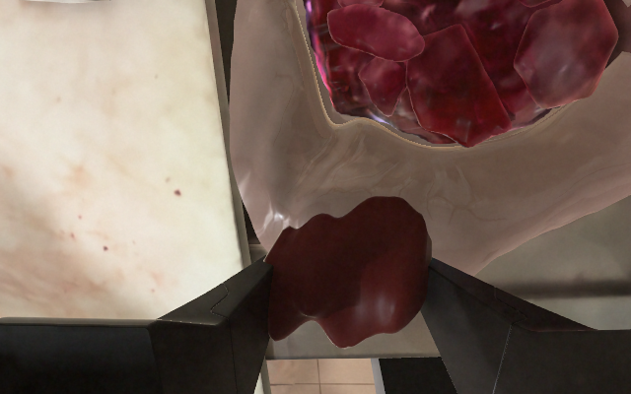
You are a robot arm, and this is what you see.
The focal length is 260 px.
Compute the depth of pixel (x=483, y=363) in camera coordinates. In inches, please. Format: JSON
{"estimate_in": 2.5}
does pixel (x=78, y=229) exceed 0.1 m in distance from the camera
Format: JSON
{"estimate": true}
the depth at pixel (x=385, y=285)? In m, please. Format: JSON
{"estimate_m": 0.083}
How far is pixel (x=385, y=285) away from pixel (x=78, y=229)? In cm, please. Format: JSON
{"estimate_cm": 24.4}
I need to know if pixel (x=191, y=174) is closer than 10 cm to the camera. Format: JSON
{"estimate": false}
